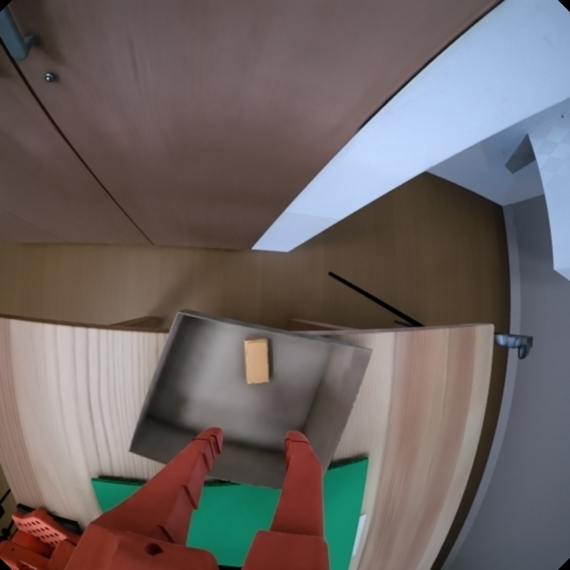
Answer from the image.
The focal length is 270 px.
Q1. farther from camera: the cupboard located at x=29, y=233 than the beige toy brick located at x=254, y=361? Return a boolean.
A1. true

Q2. farther from camera: the spot at pixel x=131, y=250 than the spot at pixel x=87, y=439? Return a boolean.
A2. true

Q3. farther from camera: the spot at pixel x=70, y=152 than the spot at pixel x=197, y=344? Return a boolean.
A3. true

